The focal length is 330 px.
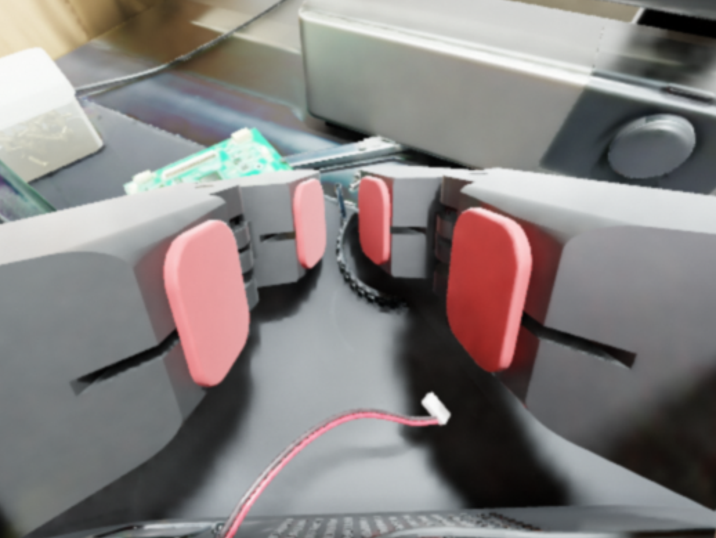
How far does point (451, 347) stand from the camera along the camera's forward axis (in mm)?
148

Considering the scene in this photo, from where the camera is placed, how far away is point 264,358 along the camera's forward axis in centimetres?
14.2

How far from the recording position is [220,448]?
0.122 m

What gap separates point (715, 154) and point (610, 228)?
155 millimetres

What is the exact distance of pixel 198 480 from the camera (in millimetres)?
116

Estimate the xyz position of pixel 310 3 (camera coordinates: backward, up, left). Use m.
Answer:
(-0.182, 0.142, 0.027)

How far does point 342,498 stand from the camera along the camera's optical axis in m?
0.115

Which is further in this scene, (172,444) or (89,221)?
(172,444)

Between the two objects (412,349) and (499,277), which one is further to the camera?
(412,349)

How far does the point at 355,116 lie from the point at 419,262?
127mm

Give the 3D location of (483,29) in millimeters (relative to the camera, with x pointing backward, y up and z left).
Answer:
(-167, 115, -60)

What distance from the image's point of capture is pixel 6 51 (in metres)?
0.253

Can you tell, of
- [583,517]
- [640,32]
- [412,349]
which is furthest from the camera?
[640,32]

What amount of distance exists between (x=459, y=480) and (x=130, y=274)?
0.421 ft

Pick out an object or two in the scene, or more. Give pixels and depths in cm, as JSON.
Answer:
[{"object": "curved toothed strip", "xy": [353, 280], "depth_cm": 15.5}]

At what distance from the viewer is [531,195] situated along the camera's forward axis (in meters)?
0.069

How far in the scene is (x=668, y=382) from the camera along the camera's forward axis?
4.9 centimetres

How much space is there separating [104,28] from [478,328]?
43.0cm
